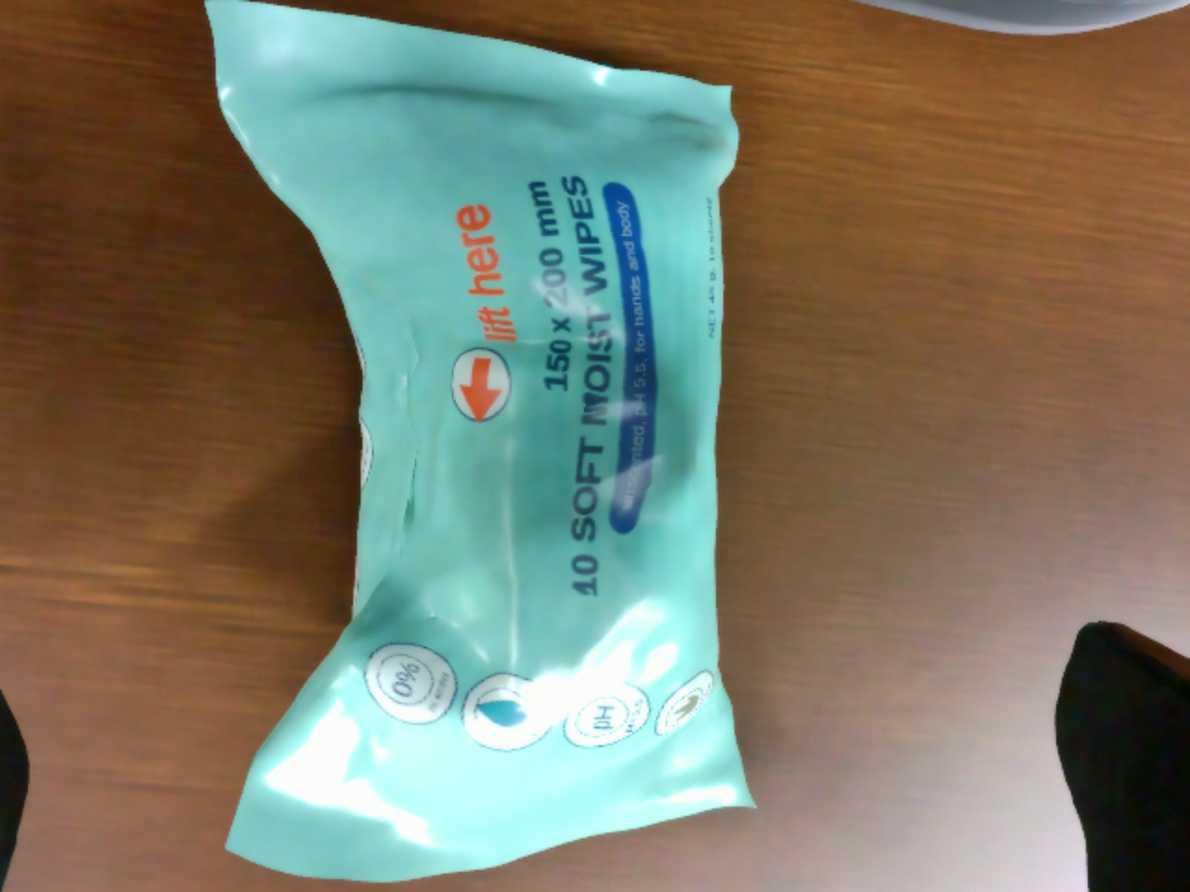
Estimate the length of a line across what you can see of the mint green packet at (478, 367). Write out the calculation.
Physical size ≈ 12.1 cm
Edge pixels: (471, 35), (491, 867)
Apparent size = sqrt((491 - 471)^2 + (867 - 35)^2) = 832 px
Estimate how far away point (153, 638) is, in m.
0.179
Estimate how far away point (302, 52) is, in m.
0.130
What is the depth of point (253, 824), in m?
0.137
